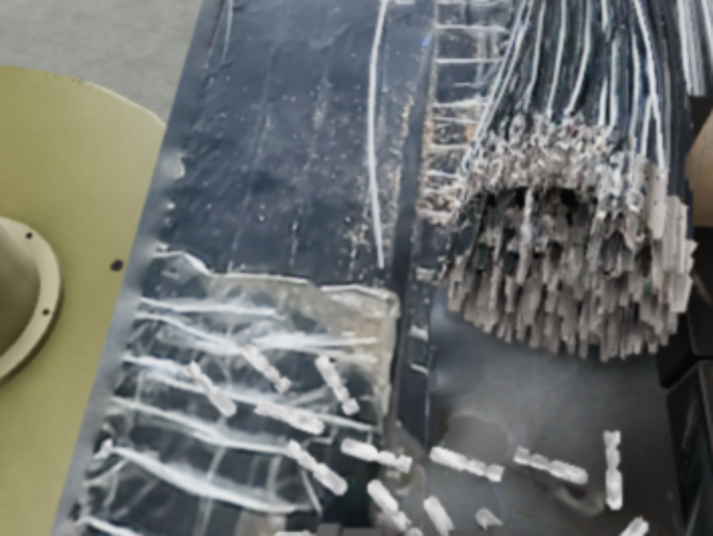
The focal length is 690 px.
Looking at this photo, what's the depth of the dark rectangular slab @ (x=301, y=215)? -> Looks like 19.2 centimetres.
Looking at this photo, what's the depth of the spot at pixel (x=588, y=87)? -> Looks like 14.8 centimetres.
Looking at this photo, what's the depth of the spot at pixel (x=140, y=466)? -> Looks like 16.3 centimetres.
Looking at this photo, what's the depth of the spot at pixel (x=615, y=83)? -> Looks like 14.2 centimetres.
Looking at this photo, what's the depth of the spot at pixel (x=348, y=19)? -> Looks like 22.7 centimetres.
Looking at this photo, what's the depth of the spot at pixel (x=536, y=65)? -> Looks like 15.3 centimetres.
